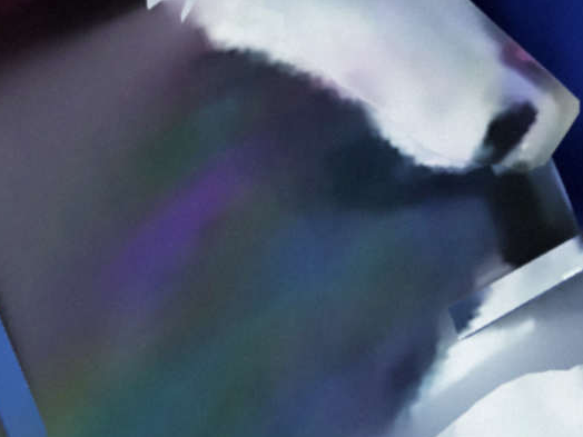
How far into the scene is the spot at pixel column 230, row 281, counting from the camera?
Roughly 758 mm
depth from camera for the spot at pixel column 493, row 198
Roughly 808 mm
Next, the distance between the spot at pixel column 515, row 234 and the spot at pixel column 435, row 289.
Roughly 67 mm
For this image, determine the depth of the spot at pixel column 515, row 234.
Roughly 805 mm
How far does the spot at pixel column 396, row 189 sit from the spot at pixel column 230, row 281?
Roughly 112 mm
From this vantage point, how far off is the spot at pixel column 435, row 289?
Roughly 775 mm
